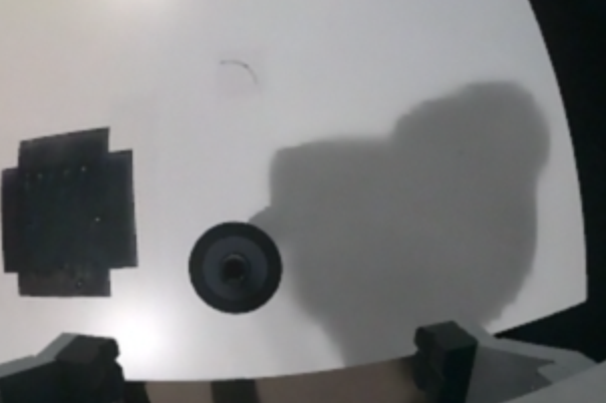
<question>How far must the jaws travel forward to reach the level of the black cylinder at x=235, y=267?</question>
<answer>About 1.6 inches</answer>
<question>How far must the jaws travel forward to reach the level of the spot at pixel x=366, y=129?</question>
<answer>About 9.2 inches</answer>
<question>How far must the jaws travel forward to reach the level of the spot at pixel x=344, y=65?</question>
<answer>About 9.7 inches</answer>
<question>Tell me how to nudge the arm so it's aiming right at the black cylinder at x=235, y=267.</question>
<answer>Left: 0.4 inches, up: 0.6 inches</answer>
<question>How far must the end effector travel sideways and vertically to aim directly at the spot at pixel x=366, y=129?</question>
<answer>Right: 3.7 inches, up: 3.2 inches</answer>
